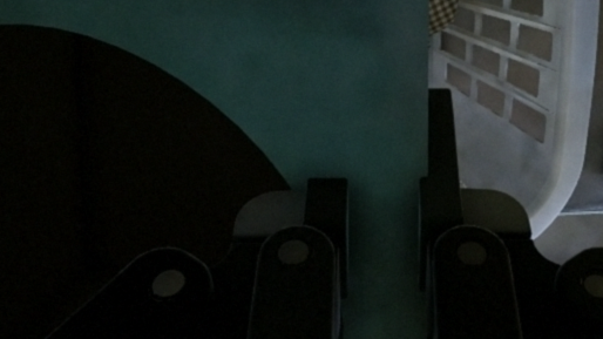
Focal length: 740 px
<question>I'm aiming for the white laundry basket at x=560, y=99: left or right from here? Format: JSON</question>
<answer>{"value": "right"}</answer>
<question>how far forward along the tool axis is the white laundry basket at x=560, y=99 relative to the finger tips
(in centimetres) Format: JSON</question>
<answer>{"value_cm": 32.6}</answer>
